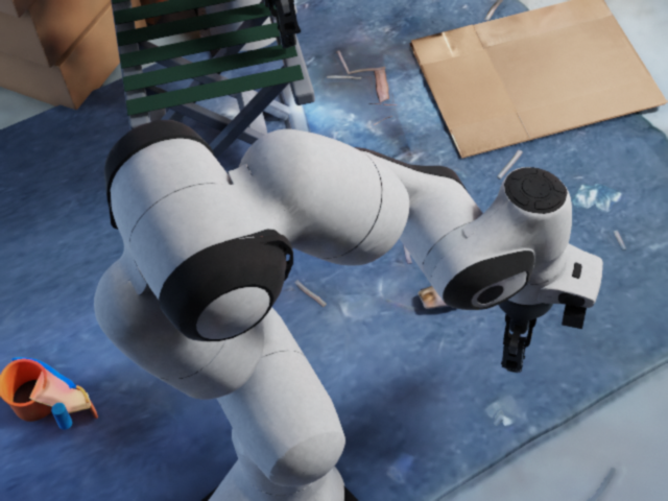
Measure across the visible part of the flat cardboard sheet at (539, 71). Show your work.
Physical span ≈ 37.0 cm
Endpoints: (434, 99), (633, 47)
Span in pixels = √((633 - 434)² + (99 - 47)²) = 206 px
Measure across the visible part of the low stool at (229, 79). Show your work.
Physical span ≈ 27.6 cm
Endpoints: (122, 79), (309, 79)
Span in pixels = 309 - 122 = 187 px
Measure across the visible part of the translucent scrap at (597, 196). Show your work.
Physical span ≈ 6.8 cm
Endpoints: (576, 193), (618, 200)
Span in pixels = √((618 - 576)² + (200 - 193)²) = 43 px
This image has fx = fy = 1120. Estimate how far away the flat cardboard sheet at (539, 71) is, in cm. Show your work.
Distance from the camera = focal length · physical span / span in pixels = 1120 · 37.0 / 206 = 201.2 cm
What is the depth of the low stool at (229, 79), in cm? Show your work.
Distance from the camera = focal length · physical span / span in pixels = 1120 · 27.6 / 187 = 165.3 cm
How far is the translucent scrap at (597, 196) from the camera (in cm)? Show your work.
Distance from the camera = focal length · physical span / span in pixels = 1120 · 6.8 / 43 = 177.1 cm
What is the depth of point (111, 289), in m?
1.017
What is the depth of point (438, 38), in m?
2.022
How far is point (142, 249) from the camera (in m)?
0.949
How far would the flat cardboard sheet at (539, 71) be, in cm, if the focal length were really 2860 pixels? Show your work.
Distance from the camera = focal length · physical span / span in pixels = 2860 · 37.0 / 206 = 513.7 cm
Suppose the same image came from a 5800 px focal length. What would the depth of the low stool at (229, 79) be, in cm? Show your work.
Distance from the camera = focal length · physical span / span in pixels = 5800 · 27.6 / 187 = 856.0 cm
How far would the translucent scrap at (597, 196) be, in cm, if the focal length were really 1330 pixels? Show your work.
Distance from the camera = focal length · physical span / span in pixels = 1330 · 6.8 / 43 = 210.3 cm
